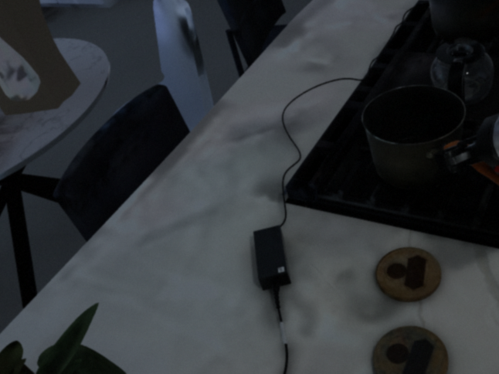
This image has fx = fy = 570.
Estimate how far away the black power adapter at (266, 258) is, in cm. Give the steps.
True size ≈ 5.0 cm
Edges: (256, 260), (286, 255)
Size in pixels = √((286 − 256)² + (260 − 255)²) = 30 px
Distance from the camera = focal length × true size ÷ size in pixels = 570 × 5.0 ÷ 30 = 95.0 cm
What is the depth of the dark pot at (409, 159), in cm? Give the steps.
True size ≈ 15.2 cm
Edges: (367, 137), (461, 137)
Size in pixels = 461 − 367 = 94 px
Distance from the camera = focal length × true size ÷ size in pixels = 570 × 15.2 ÷ 94 = 92.2 cm
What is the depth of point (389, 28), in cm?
151.2
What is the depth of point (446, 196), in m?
0.953
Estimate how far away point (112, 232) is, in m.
1.112
